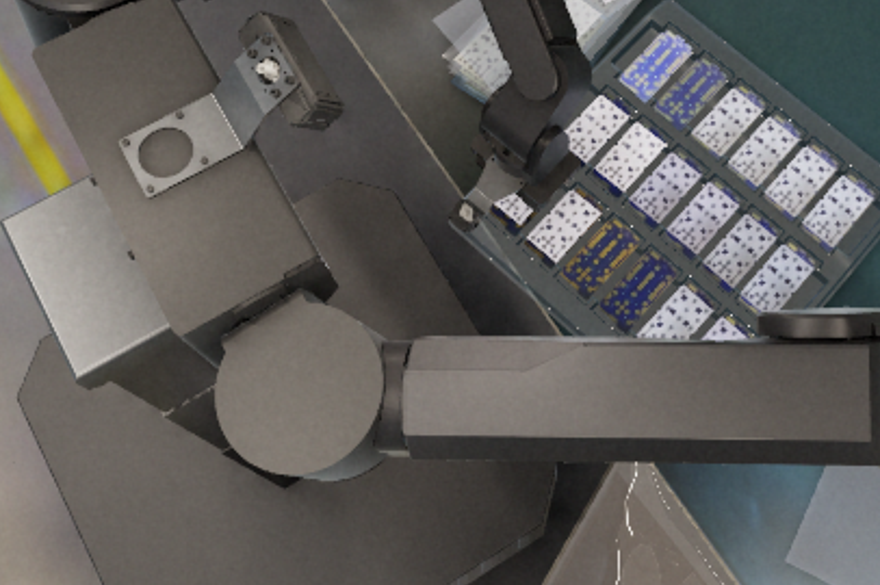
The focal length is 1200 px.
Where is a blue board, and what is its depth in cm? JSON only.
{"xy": [631, 287], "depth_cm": 132.2}
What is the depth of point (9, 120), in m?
2.126
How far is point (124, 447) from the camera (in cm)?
169.0
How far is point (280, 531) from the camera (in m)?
1.659
